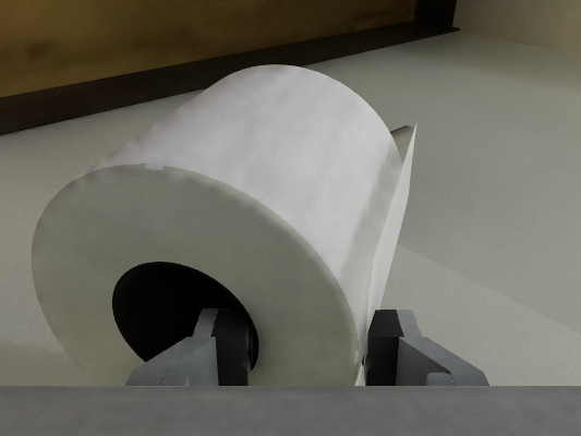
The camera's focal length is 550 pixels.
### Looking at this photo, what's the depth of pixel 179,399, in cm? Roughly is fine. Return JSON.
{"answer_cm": 11}

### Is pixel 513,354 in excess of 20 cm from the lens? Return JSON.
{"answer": true}

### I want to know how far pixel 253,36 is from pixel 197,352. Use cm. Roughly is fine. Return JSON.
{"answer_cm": 93}

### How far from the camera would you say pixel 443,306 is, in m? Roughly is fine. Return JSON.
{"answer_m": 0.40}

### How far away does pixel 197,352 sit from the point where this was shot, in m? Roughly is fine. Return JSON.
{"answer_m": 0.14}

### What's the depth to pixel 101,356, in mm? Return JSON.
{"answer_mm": 181}

